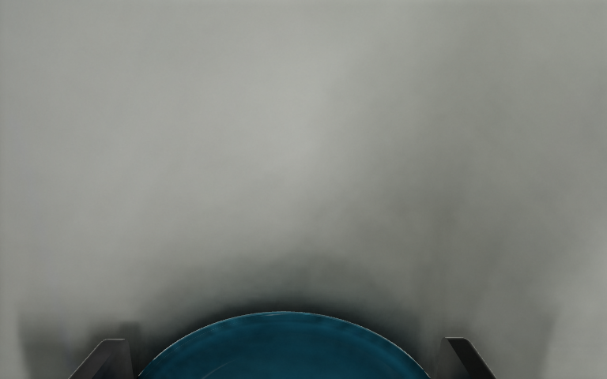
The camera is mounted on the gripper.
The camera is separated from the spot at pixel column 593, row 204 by 9.2 cm.
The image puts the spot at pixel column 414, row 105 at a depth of 8.5 cm.
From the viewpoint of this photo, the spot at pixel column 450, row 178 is 9.0 cm away.
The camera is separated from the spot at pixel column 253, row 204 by 9.1 cm.
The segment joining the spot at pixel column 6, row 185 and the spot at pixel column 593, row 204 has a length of 15.5 cm.
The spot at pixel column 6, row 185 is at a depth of 9.0 cm.
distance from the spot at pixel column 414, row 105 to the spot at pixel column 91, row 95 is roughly 8.0 cm
